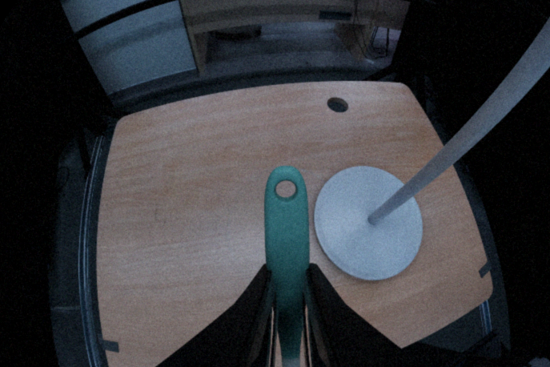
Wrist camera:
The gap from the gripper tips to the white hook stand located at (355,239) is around 29.1 centimeters.
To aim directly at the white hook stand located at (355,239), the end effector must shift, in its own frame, down.
